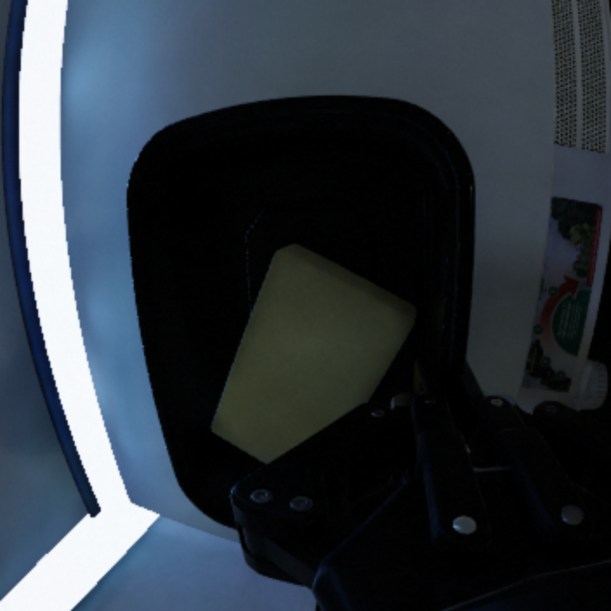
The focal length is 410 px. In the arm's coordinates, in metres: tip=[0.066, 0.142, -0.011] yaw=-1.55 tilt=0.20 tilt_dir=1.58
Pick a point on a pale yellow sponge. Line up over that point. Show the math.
Pale yellow sponge: pixel (315, 334)
Spot straight below the gripper: (442, 325)
Offset right in the picture ~ -0.056 m
Offset up in the picture ~ 0.016 m, after correcting for the viewing angle (in raw pixels, the point is below the landing spot)
Picture right, in the arm's axes = (cos(yaw), sin(yaw)) = (cos(-1.55), sin(-1.55)) = (0.021, -1.000)
Picture up, in the arm's axes = (-sin(yaw), cos(yaw)) = (1.000, 0.021)
Move = offset right * picture right + offset up * picture up = -0.056 * (0.021, -1.000) + 0.016 * (1.000, 0.021) = (0.015, 0.056) m
New position = tip + move = (0.066, 0.142) + (0.015, 0.056) = (0.081, 0.198) m
Length of the move = sqrt(0.015**2 + 0.056**2) = 0.058 m
Already lined up (within 0.02 m)? 0.058 >= 0.02, so no
